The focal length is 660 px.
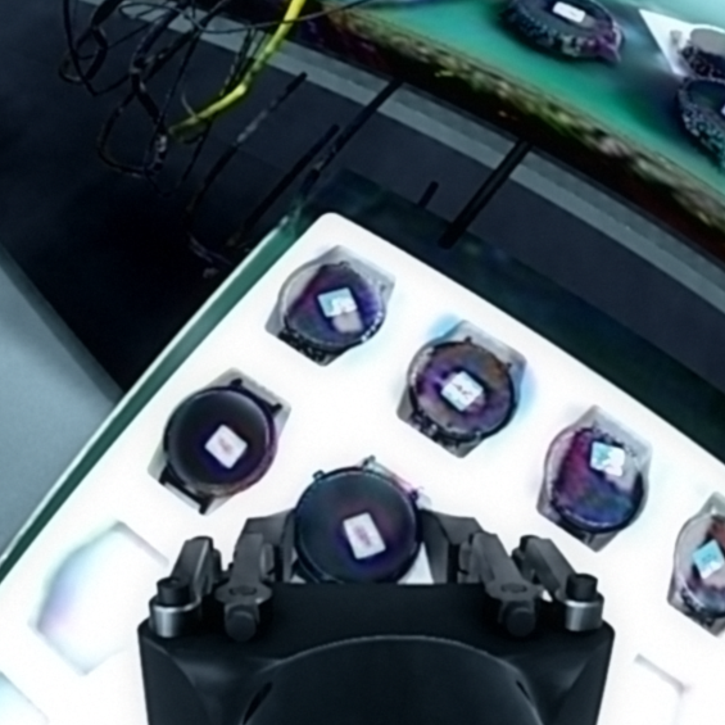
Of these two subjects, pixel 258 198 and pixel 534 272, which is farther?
pixel 258 198

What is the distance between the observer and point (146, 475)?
0.240 meters

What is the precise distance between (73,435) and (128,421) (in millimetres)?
409

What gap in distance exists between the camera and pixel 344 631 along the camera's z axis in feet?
0.372

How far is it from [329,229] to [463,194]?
0.939m

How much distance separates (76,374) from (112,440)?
0.442 metres

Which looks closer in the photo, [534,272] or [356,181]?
[534,272]

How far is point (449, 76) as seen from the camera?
9.88 inches

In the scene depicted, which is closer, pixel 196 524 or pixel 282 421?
pixel 196 524

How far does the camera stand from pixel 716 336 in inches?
42.44

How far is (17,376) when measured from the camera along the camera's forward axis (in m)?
0.687

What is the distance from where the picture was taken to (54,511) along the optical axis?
28.1 cm

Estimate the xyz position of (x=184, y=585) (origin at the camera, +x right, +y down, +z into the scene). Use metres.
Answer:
(-0.032, 0.040, 0.110)

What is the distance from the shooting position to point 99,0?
3.980 feet

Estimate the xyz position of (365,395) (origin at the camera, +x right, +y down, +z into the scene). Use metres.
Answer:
(0.001, 0.013, 0.261)

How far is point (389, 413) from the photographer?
0.258 metres

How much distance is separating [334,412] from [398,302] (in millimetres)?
59
